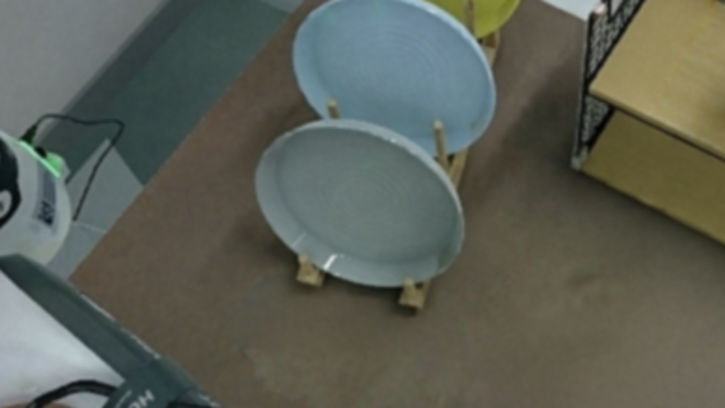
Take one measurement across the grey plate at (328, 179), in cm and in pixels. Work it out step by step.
True size ≈ 18.6 cm
Edges: (262, 153), (459, 251)
Size in the image = sqrt((459 - 262)^2 + (251 - 153)^2) = 220 px
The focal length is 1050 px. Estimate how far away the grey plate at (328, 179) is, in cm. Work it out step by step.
Distance = focal length * true size / size in the image = 1050 * 18.6 / 220 = 88.8 cm
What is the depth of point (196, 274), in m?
0.976
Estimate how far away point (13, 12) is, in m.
1.657
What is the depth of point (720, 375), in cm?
91.5
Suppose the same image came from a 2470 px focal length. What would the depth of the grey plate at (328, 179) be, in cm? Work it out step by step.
Distance = focal length * true size / size in the image = 2470 * 18.6 / 220 = 208.8 cm
